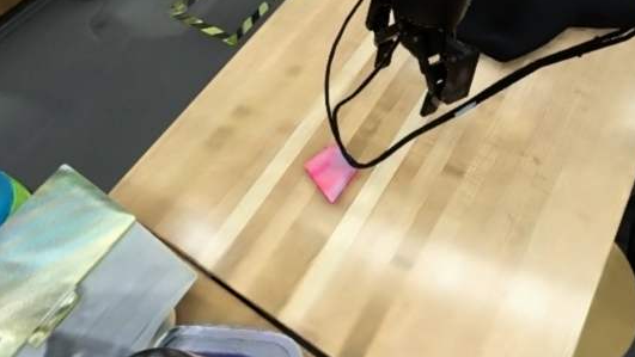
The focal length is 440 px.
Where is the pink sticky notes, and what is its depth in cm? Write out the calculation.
Position in the image: (330, 177)
Edges: (319, 154), (345, 188)
Size in the image = √((345 − 319)² + (188 − 154)²) = 43 px
Physical size ≈ 6.1 cm
Distance from the camera = focal length × physical size ÷ size in the image = 440 × 6.1 ÷ 43 = 62.4 cm
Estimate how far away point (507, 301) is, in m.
0.497
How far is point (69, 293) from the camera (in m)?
0.330
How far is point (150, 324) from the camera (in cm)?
44.7
